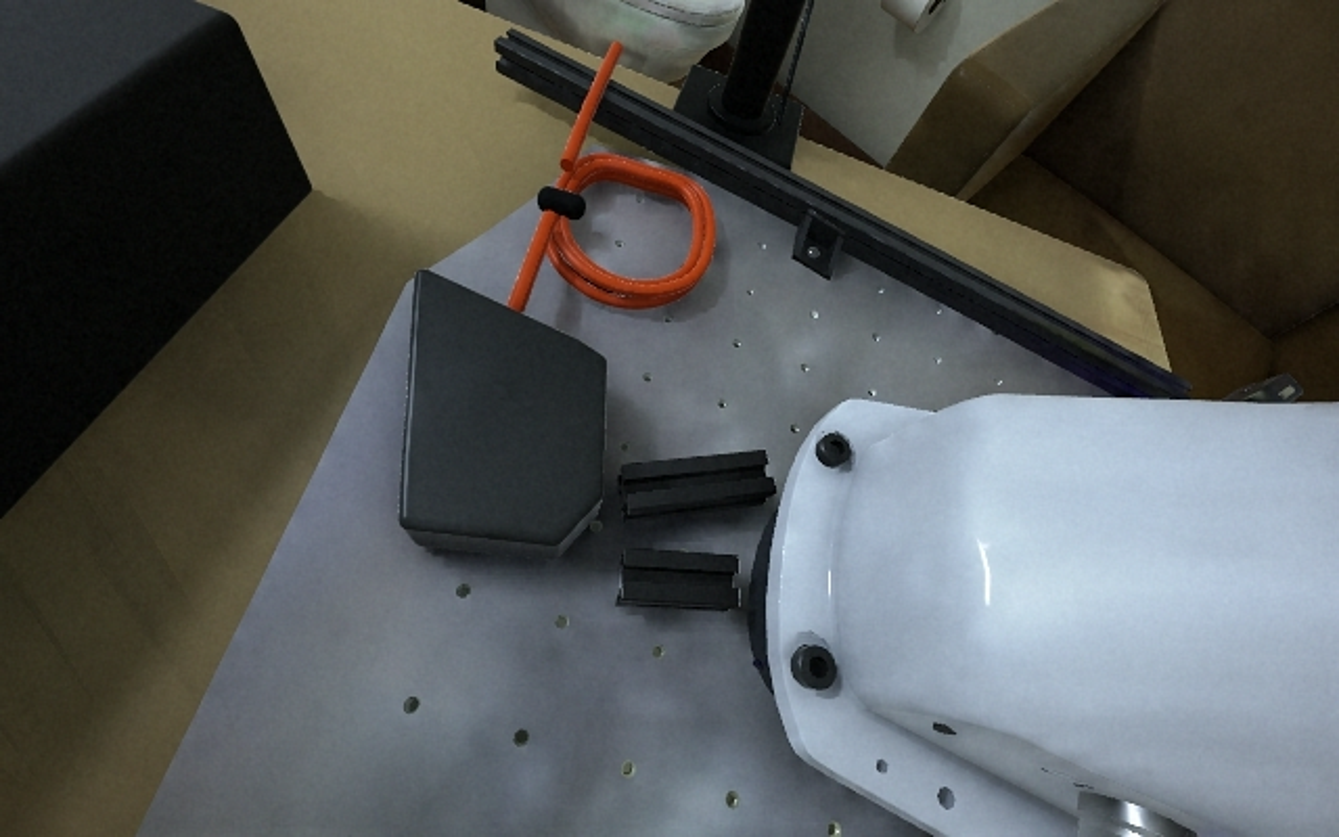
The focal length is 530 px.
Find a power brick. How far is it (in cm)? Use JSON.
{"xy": [469, 461], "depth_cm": 19.6}
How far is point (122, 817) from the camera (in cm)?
16.4
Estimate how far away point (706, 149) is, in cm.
32.5
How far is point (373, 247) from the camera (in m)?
0.28
